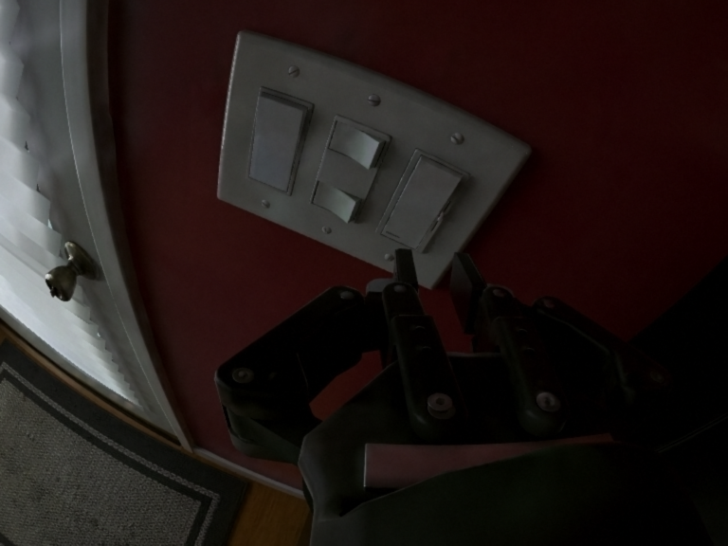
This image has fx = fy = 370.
viewer distance to the light switch plate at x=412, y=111 (inches)	6.8
claw alignment to the light switch plate (inches; count left and up as positive)	[+0.3, +2.8]
the surface at x=193, y=298 left or right of hand	left
lateral correction for the surface at x=349, y=14	left
delta to the light switch at pixel x=442, y=182 (gripper frame) (inches; positive means left and up and forward)	[-0.4, +1.3, +1.5]
end effector to the surface at x=349, y=14 axial (inches)	1.4
L/R of the surface at x=233, y=327 w.r.t. gripper	left
